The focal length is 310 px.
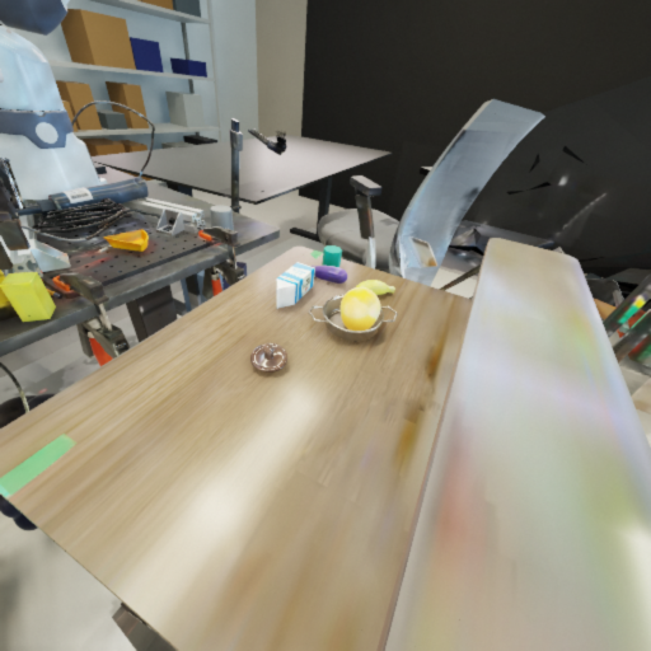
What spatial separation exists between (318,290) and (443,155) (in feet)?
2.052

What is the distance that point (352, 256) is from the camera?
47.17 inches

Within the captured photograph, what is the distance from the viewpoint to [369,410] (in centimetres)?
38.8

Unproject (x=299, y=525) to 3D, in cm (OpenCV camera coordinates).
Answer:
(-2.3, 17.9, 27.9)

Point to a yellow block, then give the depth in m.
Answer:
(22, 285), 0.392 m

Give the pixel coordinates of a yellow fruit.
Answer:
(357, 308)

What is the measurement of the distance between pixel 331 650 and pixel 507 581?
0.151 metres

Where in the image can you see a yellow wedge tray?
[134, 240]

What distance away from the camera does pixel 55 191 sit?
23.28 inches

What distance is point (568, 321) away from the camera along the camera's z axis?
350 millimetres

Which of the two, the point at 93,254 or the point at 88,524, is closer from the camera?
the point at 88,524

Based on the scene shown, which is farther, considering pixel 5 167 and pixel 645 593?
pixel 5 167

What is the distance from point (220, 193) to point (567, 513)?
1.072m

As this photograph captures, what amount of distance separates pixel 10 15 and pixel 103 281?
30.7 cm

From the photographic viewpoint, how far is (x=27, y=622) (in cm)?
69.1

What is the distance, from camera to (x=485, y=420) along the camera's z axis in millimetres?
226

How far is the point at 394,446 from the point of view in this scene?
1.151 ft

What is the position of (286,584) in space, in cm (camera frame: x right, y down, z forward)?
(-3.0, 20.3, 24.6)

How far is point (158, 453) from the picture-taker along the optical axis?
1.044 feet

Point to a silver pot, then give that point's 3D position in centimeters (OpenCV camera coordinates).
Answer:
(333,309), at (1.4, -2.8, 54.1)

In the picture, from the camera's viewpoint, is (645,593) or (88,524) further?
(88,524)
